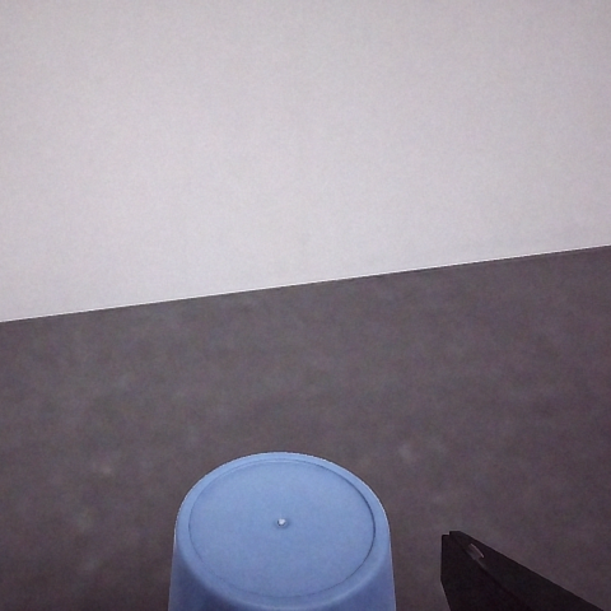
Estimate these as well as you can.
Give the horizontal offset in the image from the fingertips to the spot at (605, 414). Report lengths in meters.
0.22 m to the right
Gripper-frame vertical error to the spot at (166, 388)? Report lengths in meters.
0.08 m down
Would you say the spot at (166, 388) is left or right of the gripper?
left
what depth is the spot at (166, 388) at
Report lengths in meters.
0.43 m
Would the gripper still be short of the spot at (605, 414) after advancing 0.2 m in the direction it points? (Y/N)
Y
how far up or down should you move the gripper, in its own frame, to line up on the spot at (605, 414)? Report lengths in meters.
0.08 m down
